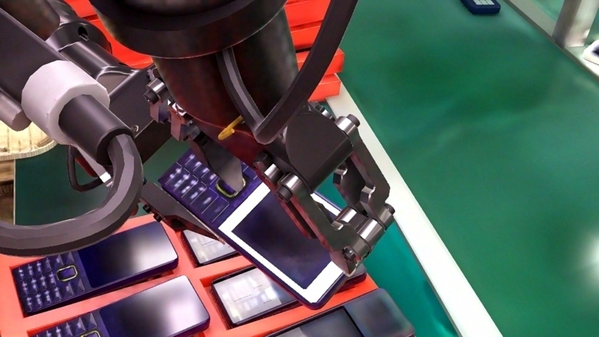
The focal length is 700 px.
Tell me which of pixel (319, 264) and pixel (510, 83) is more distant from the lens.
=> pixel (510, 83)
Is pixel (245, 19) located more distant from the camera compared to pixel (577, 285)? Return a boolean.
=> false
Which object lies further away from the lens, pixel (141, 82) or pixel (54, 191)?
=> pixel (54, 191)
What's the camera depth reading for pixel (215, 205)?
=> around 15.7 inches
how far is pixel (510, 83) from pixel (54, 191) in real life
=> around 23.9 inches
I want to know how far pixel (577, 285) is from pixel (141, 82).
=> around 18.0 inches
